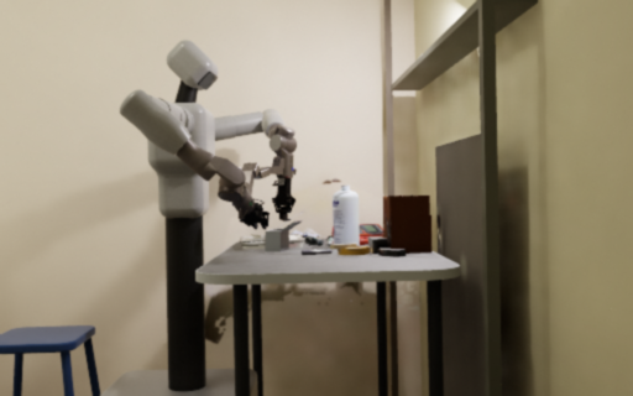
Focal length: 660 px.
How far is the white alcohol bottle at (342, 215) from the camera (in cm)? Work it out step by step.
Actual span ≈ 8.6 cm
Edge pixels: (332, 216), (358, 215)
Span in the image = √((358 - 332)² + (216 - 215)²) = 26 px
Distance = focal length · actual span / span in the image = 660 · 8.6 / 26 = 218.3 cm
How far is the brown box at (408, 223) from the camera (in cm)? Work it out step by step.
Actual span ≈ 15.6 cm
Edge pixels: (383, 223), (431, 223)
Span in the image = 431 - 383 = 48 px
Distance = focal length · actual span / span in the image = 660 · 15.6 / 48 = 214.5 cm
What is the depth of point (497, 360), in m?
1.528
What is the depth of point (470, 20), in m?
1.674
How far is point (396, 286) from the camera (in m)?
2.833
